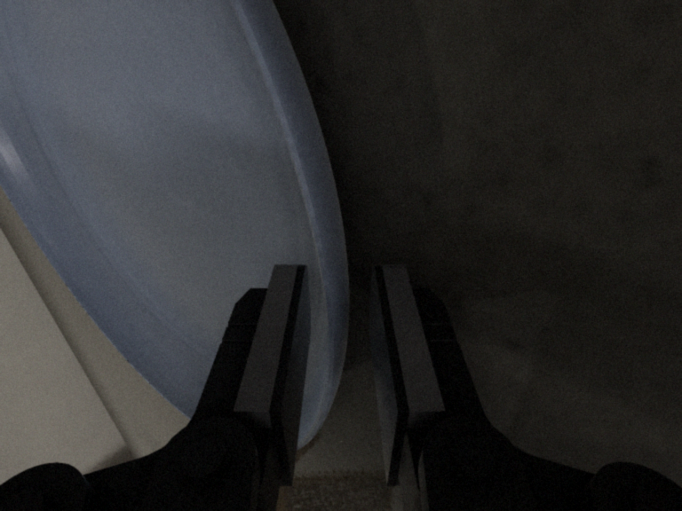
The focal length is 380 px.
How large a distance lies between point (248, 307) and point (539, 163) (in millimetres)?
59

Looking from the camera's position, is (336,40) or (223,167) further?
(223,167)

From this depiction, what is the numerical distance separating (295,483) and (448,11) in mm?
235

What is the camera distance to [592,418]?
0.080m

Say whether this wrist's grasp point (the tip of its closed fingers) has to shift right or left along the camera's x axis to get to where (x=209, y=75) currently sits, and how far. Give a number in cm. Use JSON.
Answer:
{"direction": "left", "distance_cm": 3.3}

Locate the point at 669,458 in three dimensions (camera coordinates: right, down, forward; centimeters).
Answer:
(6.3, 3.9, 7.3)

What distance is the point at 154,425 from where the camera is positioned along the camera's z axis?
42.1cm

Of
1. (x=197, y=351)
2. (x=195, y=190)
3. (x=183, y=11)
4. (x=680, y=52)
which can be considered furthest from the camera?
(x=197, y=351)

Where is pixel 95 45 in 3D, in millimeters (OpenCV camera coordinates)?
(-80, -68, 123)

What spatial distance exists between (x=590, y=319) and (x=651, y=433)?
0.087ft

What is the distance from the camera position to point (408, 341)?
63mm

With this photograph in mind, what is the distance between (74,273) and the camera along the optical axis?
0.226m

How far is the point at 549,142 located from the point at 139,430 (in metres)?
0.601

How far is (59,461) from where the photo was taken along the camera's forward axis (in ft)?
2.008

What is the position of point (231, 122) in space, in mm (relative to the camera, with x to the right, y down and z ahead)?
(-29, -35, 100)

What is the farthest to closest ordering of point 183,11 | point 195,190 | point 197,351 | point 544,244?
point 197,351 > point 195,190 > point 183,11 > point 544,244

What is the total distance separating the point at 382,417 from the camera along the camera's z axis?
0.070 m

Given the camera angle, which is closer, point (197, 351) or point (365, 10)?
point (365, 10)

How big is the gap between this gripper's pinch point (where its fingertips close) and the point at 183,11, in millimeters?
82

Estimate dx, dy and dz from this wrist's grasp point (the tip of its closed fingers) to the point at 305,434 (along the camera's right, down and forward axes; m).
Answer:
(-0.010, 0.039, 0.028)

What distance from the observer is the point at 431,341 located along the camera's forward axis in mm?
69

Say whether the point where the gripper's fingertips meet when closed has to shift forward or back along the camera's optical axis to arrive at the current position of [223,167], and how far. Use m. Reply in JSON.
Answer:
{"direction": "forward", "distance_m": 0.028}

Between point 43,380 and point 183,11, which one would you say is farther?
point 43,380

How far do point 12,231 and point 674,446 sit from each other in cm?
53.5

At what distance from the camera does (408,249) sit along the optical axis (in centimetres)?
8.9

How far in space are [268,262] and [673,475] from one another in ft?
0.351

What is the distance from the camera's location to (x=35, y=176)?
212mm
